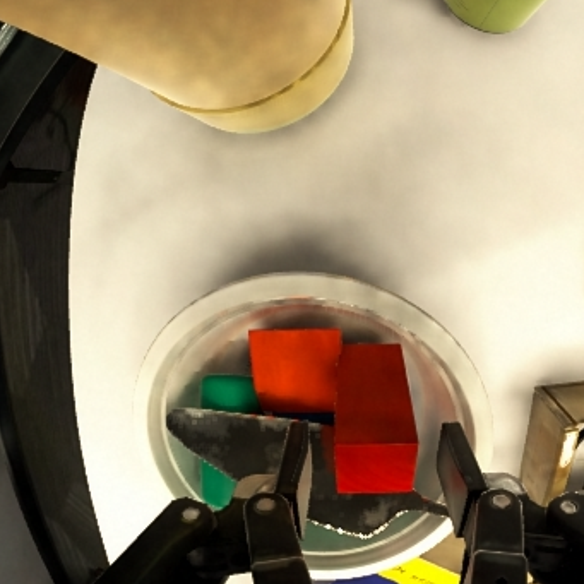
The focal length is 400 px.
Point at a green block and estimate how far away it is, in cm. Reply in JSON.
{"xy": [216, 387], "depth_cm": 16.8}
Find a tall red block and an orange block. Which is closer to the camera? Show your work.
Tall red block: at (384, 461), depth ≈ 13.0 cm
Orange block: at (292, 382), depth ≈ 17.4 cm
Compare the depths: 13.0 < 17.4
Closer: tall red block
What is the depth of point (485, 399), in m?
0.144
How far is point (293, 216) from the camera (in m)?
0.191
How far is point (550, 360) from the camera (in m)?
0.204
